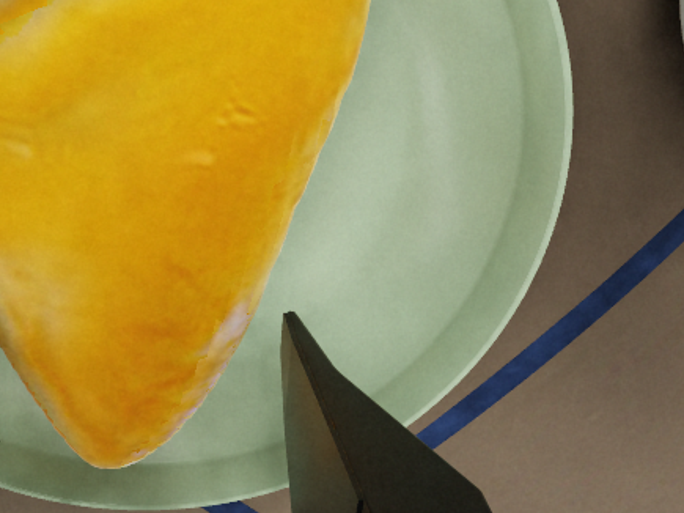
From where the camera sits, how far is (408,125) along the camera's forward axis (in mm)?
200

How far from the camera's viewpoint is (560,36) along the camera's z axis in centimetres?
16.9

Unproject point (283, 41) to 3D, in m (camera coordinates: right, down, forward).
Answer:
(-0.010, -0.039, 0.146)

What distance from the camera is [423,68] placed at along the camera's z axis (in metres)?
0.192

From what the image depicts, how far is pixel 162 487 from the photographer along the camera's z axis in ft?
0.707

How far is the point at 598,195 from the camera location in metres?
0.229

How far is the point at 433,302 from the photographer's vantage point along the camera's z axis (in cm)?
21.4

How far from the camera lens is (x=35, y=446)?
20.8 centimetres

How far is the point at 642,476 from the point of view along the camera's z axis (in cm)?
29.9
